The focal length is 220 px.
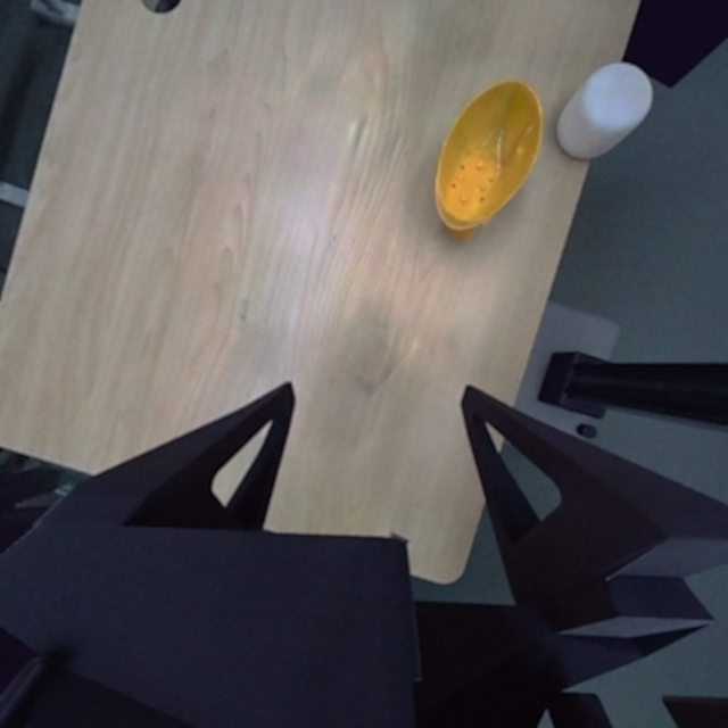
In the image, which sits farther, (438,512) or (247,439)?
(438,512)

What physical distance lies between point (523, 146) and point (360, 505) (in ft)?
1.30

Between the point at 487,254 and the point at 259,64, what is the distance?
0.33m

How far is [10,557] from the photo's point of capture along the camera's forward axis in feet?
0.12

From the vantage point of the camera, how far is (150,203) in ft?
0.84

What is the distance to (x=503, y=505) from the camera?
0.09 meters

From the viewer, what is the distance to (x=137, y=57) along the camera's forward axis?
0.25m

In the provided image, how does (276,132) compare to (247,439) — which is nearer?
(247,439)

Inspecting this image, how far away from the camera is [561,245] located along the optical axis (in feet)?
0.81

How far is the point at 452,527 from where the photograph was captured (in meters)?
0.25

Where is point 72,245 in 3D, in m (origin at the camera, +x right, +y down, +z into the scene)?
(-0.335, -0.136, 0.257)

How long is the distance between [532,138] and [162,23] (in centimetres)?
42.4

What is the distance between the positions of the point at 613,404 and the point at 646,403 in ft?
0.23

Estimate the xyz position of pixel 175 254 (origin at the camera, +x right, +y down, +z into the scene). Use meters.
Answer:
(-0.214, -0.125, 0.255)

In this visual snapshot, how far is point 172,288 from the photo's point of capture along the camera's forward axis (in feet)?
0.84

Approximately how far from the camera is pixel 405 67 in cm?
24.8

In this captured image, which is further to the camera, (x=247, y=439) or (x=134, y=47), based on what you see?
(x=134, y=47)
